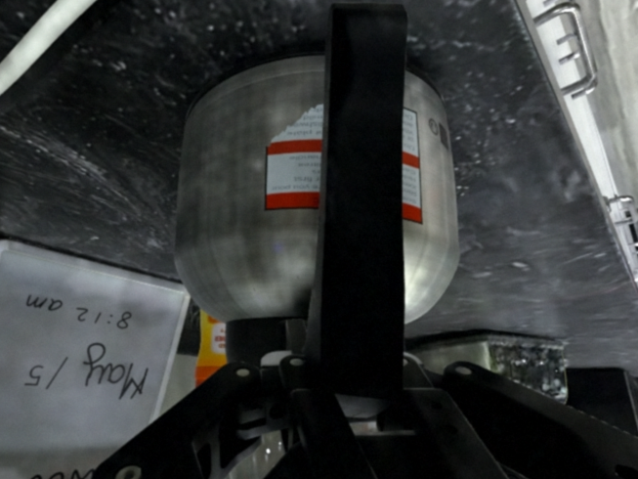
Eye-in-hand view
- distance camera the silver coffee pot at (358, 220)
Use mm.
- 116 millimetres
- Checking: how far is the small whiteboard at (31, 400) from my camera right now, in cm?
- 39.7 centimetres
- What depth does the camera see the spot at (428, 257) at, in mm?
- 175 millimetres
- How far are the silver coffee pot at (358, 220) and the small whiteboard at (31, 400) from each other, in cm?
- 52.1 centimetres
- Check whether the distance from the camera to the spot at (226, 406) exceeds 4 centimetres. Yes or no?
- Yes
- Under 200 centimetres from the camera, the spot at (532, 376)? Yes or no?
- Yes
